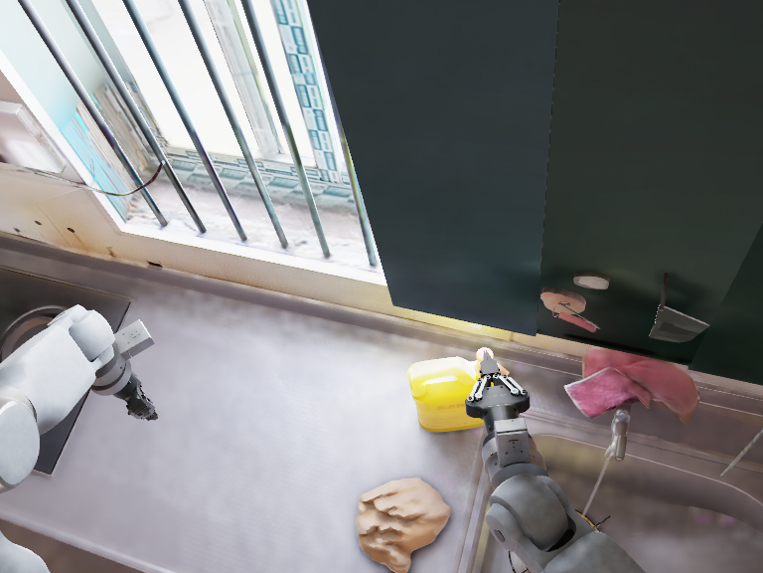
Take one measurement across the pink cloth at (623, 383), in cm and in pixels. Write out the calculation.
Real span ≈ 19.4 cm
Edges: (576, 381), (697, 388)
Apparent span = √((697 − 576)² + (388 − 381)²) = 121 px
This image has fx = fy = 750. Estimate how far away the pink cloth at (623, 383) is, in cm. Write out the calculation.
Distance from the camera = focal length × real span / apparent span = 750 × 19.4 / 121 = 120.2 cm
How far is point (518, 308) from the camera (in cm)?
92.0
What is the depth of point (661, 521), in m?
1.45
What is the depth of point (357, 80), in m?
0.65
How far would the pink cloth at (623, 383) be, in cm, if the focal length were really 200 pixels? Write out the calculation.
Distance from the camera = focal length × real span / apparent span = 200 × 19.4 / 121 = 32.1 cm
